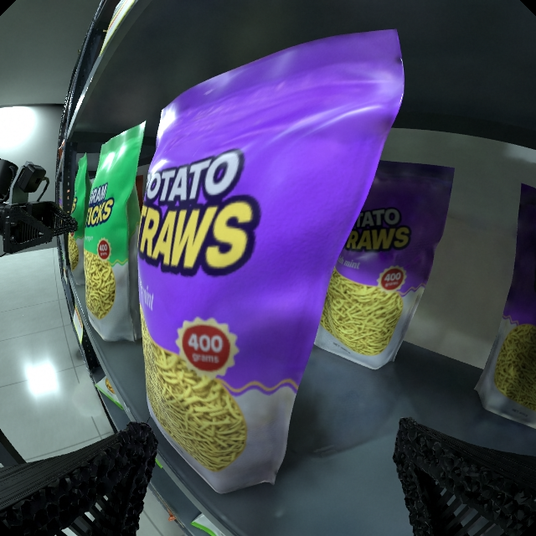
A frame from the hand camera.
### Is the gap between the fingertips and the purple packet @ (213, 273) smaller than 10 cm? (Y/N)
Y

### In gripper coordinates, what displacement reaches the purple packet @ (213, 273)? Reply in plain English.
Measured from the fingertips in the gripper's own frame, the purple packet @ (213, 273) lies 2.3 cm left, 5.6 cm up and 3.2 cm forward.

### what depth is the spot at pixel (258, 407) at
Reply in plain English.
About 11.7 cm.

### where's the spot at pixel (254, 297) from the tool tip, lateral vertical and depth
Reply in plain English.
It needs 0.8 cm left, 4.5 cm up and 3.7 cm forward.

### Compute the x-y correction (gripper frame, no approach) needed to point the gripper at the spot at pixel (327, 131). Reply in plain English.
Aligning the claw with the spot at pixel (327, 131) in the gripper frame takes 1.9 cm right and 11.0 cm up.

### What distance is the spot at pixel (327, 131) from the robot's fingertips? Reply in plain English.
The fingertips are 11.5 cm from the spot at pixel (327, 131).

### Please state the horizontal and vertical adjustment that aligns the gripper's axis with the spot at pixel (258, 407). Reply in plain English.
The alignment correction needed for the spot at pixel (258, 407) in the gripper frame is 0.8 cm left and 1.6 cm down.

